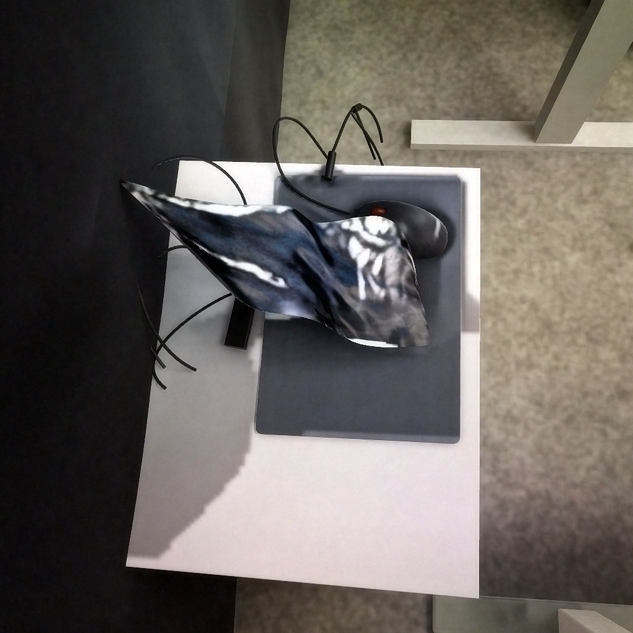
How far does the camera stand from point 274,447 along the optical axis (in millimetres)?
702

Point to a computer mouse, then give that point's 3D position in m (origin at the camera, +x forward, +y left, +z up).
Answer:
[433,238], at (0.716, -0.132, 0.088)

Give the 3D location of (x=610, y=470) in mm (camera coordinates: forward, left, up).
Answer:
(1278, -593, -311)

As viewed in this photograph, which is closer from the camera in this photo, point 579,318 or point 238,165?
point 238,165

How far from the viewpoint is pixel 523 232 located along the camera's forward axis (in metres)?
1.418

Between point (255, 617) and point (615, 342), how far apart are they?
93.5 cm

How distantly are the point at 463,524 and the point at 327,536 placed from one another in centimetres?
14.4

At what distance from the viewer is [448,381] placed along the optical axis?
700 mm

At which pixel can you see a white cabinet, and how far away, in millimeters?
(335,495), 684 millimeters

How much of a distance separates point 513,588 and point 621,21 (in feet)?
3.432

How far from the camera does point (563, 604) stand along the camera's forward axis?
1201 mm

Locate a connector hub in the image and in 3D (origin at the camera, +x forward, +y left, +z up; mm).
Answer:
(242, 332), at (725, 85, -19)

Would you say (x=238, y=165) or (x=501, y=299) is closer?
(x=238, y=165)

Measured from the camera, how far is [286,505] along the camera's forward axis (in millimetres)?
686

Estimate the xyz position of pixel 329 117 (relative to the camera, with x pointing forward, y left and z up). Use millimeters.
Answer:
(1530, -31, 480)

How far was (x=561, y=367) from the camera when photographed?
133.7cm

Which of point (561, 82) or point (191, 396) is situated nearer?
point (191, 396)

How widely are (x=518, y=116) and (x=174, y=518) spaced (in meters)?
1.229

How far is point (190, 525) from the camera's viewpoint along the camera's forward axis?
68.9 centimetres

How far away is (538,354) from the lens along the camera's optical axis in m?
1.348

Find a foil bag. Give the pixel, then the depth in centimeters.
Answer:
(282, 277), 65.3 centimeters
